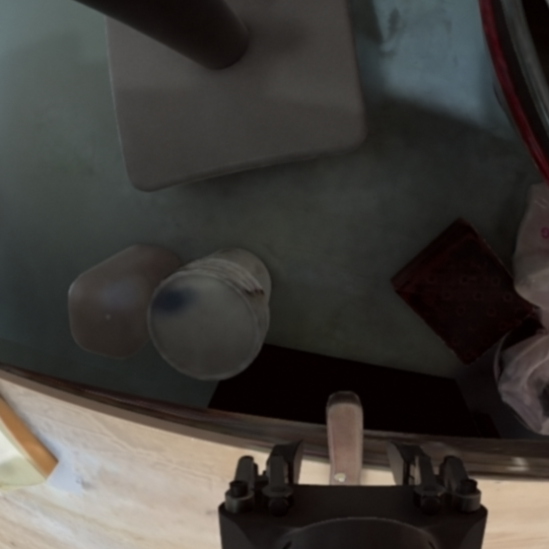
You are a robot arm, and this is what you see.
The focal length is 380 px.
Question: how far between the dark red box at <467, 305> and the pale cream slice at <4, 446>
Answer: About 110.9 cm.

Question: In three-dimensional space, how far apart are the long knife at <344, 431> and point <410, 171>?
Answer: 93.5 cm

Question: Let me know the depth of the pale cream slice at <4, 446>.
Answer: It's 26.5 cm away.

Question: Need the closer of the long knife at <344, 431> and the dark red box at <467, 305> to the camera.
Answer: Going with the long knife.

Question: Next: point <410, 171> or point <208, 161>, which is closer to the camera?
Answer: Point <208, 161> is the nearer one.

